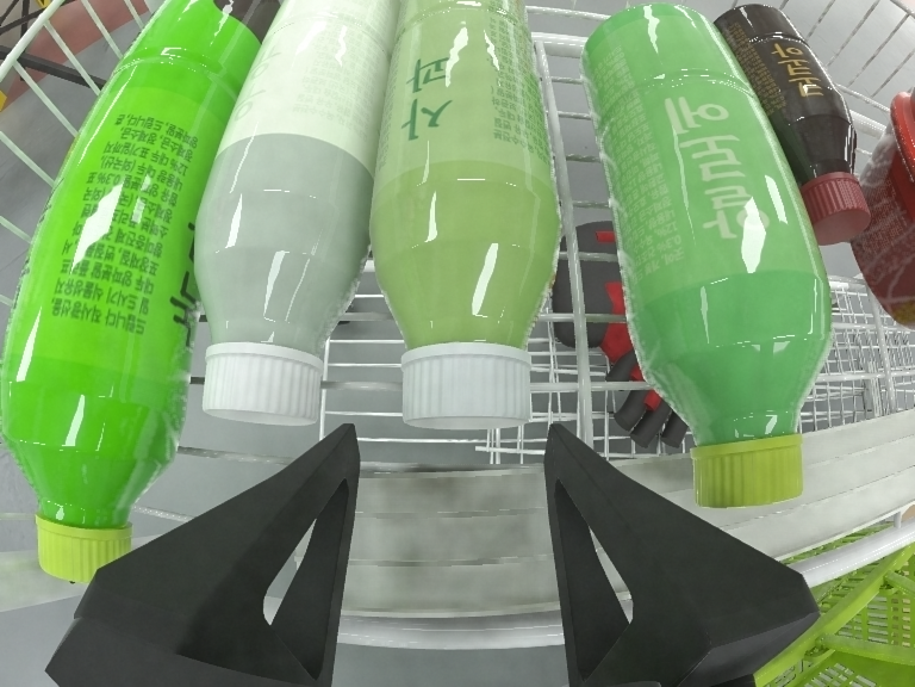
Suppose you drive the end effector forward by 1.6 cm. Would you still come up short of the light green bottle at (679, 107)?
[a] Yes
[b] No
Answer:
[a] Yes
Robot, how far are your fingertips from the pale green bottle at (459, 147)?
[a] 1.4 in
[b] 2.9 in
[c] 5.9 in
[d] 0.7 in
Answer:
[b] 2.9 in
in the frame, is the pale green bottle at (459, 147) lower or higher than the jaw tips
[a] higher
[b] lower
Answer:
[a] higher
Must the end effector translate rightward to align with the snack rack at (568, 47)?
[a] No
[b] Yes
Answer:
[b] Yes
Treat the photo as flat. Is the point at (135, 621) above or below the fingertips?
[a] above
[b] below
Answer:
[b] below
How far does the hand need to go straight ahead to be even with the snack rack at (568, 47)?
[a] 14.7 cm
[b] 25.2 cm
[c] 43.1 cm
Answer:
[a] 14.7 cm
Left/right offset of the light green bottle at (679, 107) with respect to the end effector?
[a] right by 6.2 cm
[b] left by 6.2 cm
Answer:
[a] right by 6.2 cm
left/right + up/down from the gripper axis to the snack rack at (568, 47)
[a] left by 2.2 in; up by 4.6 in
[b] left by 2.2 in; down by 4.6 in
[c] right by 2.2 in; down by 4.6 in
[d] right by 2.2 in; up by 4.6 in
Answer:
[d] right by 2.2 in; up by 4.6 in
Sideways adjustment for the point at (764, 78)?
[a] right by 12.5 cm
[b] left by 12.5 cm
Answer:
[a] right by 12.5 cm
